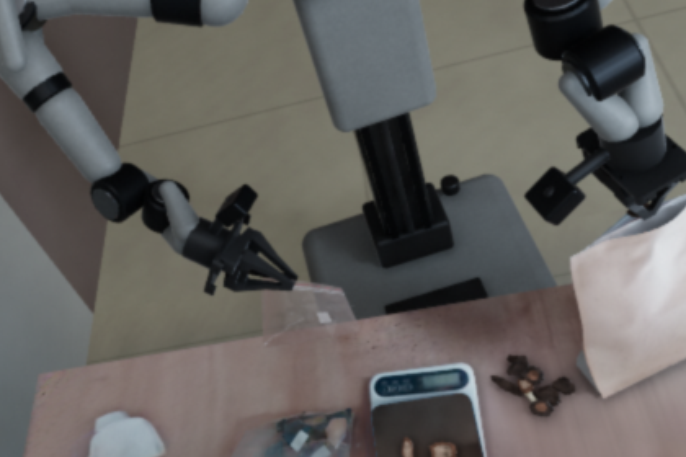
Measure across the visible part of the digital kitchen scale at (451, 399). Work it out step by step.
Real size: about 13.1 cm
Edge pixels: (374, 442), (481, 428)
Apparent size = sqrt((481 - 374)^2 + (442 - 428)^2) = 108 px
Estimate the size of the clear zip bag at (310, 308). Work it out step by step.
Real size: about 11.7 cm
Edge pixels: (263, 316), (347, 302)
Apparent size = sqrt((347 - 263)^2 + (316 - 302)^2) = 85 px
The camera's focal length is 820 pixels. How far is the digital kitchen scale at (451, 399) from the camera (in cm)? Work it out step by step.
Depth = focal length * real size / apparent size = 820 * 13.1 / 108 = 99.5 cm
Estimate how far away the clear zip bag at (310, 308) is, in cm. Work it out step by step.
Depth = focal length * real size / apparent size = 820 * 11.7 / 85 = 112.9 cm
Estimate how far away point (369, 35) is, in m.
1.179
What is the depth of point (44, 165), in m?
2.084
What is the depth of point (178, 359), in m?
1.244
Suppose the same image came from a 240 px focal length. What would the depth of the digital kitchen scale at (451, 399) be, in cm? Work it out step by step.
Depth = focal length * real size / apparent size = 240 * 13.1 / 108 = 29.1 cm
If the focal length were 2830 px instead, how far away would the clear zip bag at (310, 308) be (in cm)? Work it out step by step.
Depth = focal length * real size / apparent size = 2830 * 11.7 / 85 = 389.5 cm
